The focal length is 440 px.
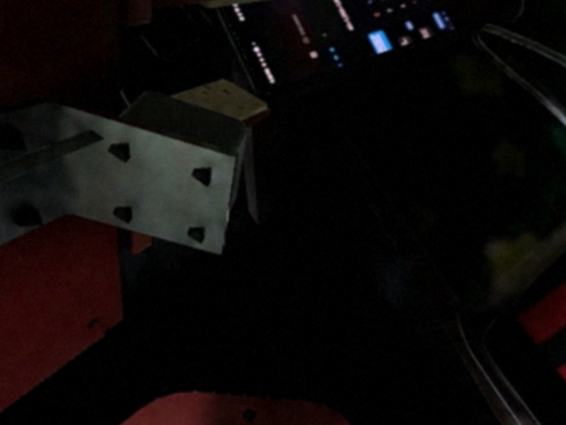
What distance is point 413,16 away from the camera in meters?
0.25

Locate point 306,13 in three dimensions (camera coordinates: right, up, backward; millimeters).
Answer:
(14, 103, -243)

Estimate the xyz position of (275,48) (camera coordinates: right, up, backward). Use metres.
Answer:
(-0.002, 0.082, -0.236)

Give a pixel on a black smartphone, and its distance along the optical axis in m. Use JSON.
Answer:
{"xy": [411, 8], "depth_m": 0.248}

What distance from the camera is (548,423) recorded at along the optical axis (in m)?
0.16

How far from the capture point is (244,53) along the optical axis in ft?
0.77

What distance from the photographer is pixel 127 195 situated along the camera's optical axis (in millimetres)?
100

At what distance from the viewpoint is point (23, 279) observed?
108mm

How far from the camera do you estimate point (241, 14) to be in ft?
0.79

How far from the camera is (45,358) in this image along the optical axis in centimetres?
12.9

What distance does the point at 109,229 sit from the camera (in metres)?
0.12
